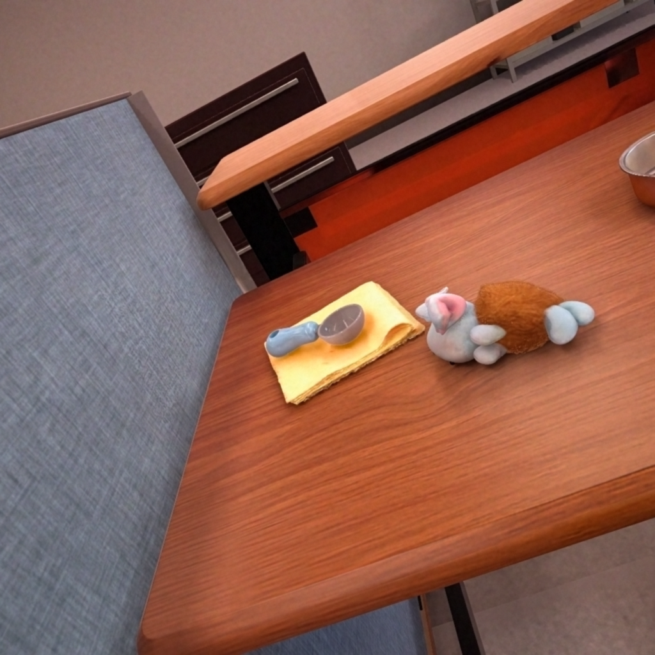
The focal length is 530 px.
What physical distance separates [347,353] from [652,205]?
225mm

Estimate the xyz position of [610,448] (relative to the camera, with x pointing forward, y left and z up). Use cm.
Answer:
(22.1, -11.8, -5.0)

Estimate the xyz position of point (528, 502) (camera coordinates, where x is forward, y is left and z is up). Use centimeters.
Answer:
(21.7, -8.2, -7.1)

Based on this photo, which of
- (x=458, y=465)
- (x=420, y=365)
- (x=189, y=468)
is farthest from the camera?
(x=189, y=468)

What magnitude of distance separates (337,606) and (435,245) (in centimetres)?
31.6

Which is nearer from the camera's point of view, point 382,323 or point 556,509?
point 556,509

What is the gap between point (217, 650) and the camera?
0.237 meters

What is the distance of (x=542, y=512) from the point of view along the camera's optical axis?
0.698 ft

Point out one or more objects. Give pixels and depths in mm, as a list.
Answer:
- blue grey utensil (350, 315): 388 mm

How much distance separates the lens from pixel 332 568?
233 millimetres

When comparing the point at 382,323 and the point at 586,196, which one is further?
the point at 586,196

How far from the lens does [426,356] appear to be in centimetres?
33.2

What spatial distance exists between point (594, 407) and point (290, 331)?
0.213 m

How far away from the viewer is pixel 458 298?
0.956ft

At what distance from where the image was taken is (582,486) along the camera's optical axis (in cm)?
21.2

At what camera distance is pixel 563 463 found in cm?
22.5

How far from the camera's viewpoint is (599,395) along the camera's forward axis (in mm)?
246

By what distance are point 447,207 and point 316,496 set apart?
344 millimetres
